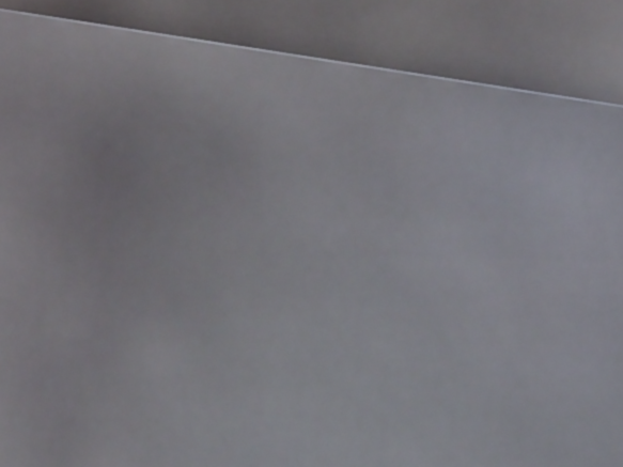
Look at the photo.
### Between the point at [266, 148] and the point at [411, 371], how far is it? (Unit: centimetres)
2.5 centimetres.

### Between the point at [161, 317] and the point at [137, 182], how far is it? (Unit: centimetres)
1.3 centimetres.

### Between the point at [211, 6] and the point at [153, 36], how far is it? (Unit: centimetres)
1.6 centimetres.

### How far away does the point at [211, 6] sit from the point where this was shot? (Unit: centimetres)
8.8 centimetres.

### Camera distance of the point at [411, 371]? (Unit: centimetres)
8.0 centimetres.

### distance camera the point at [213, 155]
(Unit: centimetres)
7.6 centimetres.

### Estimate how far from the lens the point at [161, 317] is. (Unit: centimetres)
8.0 centimetres.

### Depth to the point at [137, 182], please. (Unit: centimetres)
7.7 centimetres.

